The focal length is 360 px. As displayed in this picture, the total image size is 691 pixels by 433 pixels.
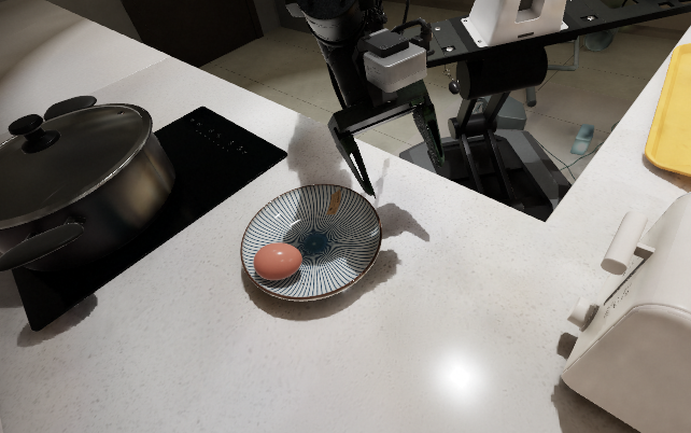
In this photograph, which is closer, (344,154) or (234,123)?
(344,154)

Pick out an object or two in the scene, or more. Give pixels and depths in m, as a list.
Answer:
- brown egg (273, 267): 0.401 m
- cookware (43, 151): 0.463 m
- cooking pot (151, 175): 0.515 m

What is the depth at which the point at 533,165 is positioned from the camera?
4.310 feet

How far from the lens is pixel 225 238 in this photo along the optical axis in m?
0.509

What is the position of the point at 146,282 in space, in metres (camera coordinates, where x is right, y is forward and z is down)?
(-0.267, 0.475, 0.088)

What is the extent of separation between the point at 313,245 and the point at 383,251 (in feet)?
0.298

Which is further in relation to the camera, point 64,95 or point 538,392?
point 64,95

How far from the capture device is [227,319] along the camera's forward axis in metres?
0.422

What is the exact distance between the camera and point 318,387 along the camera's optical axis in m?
0.359

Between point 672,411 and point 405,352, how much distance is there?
0.653 feet

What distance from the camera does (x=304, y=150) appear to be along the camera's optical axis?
24.55 inches

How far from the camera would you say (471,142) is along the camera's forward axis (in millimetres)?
1497

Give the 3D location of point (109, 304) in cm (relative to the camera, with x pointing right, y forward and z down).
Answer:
(-30.8, 46.0, 11.3)

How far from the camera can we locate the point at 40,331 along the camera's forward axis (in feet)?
1.468

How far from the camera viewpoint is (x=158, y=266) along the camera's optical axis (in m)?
0.491

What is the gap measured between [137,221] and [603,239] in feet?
1.997

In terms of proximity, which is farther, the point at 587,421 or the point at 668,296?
the point at 587,421

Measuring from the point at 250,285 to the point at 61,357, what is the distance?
9.07 inches
